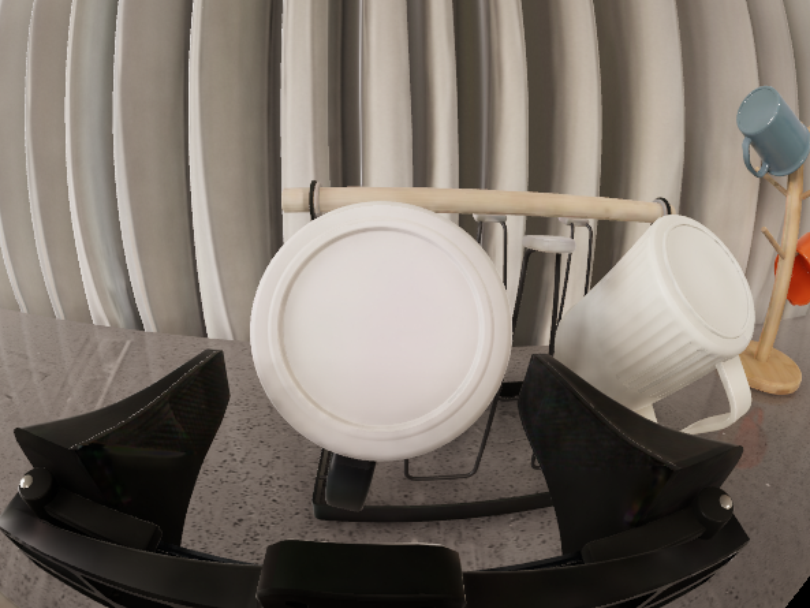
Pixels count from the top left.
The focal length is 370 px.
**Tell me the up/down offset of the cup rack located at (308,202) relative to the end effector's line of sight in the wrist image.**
Move 4.0 centimeters up.

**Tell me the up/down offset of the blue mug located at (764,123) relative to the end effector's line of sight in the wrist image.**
Move 13.3 centimeters up.

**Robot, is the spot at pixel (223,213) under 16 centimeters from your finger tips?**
No

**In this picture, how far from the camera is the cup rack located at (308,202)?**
Depth: 18.9 centimeters.

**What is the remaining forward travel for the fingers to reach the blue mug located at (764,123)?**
13.5 centimeters from the fingertips.

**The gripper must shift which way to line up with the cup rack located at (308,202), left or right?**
That's left.

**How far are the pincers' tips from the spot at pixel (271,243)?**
That's about 36.7 centimeters.

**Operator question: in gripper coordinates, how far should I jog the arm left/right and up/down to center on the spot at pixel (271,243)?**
It's 13.6 centimeters to the left and 5.6 centimeters down.

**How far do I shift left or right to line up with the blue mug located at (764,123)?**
Approximately 36.4 centimeters to the right.

